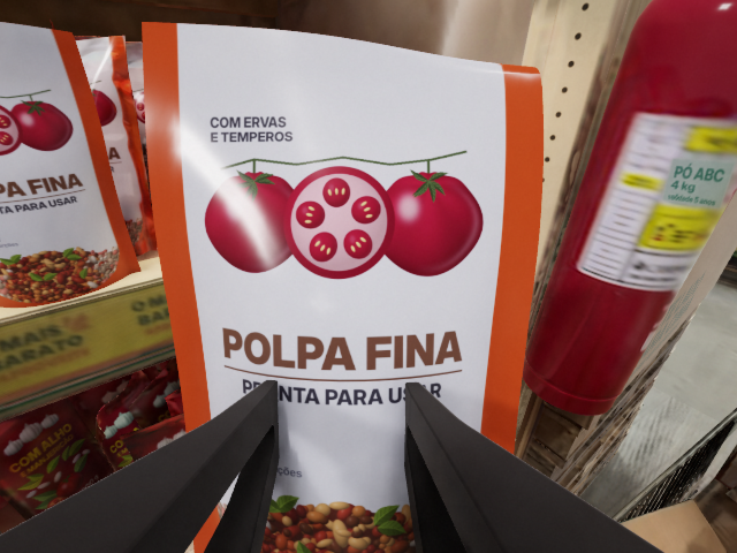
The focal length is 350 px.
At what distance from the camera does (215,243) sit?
100mm

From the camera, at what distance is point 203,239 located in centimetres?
10.1

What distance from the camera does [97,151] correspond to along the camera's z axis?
9.60 inches

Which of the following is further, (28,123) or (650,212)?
(650,212)

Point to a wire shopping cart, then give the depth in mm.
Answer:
(709,447), 768 mm

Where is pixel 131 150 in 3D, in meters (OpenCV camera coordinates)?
(-0.204, -0.109, 0.297)

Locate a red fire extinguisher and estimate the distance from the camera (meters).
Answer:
(639, 252), 0.357 meters

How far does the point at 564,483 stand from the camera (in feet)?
3.204

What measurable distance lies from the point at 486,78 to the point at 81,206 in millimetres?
277

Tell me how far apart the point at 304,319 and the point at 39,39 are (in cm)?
26.2

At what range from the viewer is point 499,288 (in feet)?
0.337

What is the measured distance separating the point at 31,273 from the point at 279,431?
25.4 centimetres

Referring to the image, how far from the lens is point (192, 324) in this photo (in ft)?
0.354

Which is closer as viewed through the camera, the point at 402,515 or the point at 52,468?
the point at 402,515

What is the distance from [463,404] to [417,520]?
0.106 ft

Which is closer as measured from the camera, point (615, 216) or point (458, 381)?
point (458, 381)

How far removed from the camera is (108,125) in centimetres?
28.1

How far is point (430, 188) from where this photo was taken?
0.327 ft

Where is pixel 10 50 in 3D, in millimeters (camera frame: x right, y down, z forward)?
(-210, -133, 200)
